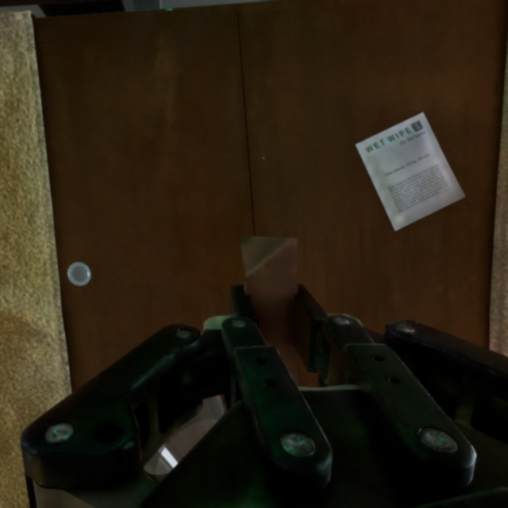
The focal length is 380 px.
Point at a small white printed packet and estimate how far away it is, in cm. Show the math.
Location: (410, 167)
Endpoints: (388, 128), (430, 213)
Apparent size = √((430 − 388)² + (213 − 128)²) = 95 px
Real size ≈ 8.0 cm
Distance = focal length × real size / apparent size = 380 × 8.0 / 95 = 32.0 cm
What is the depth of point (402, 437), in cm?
6.9
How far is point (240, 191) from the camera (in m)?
0.32
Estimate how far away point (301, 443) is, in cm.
6.8
